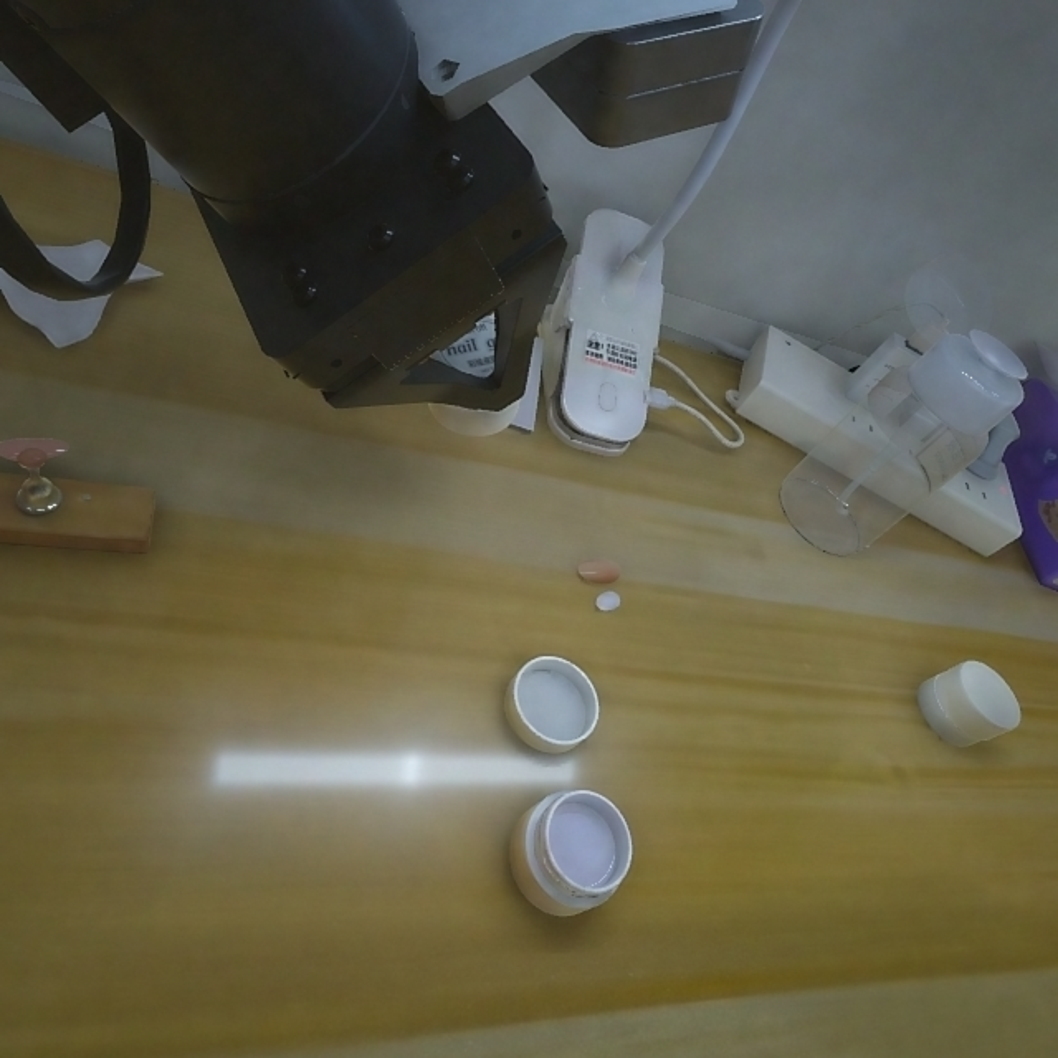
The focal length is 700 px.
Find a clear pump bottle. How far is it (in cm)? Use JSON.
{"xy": [867, 455], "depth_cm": 34.1}
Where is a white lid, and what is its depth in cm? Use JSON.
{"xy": [552, 696], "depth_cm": 25.8}
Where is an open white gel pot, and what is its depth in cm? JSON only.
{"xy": [571, 850], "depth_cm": 21.3}
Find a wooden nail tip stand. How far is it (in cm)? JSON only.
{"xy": [81, 518], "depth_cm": 22.2}
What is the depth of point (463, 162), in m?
0.138
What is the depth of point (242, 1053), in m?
0.170
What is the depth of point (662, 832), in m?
0.247
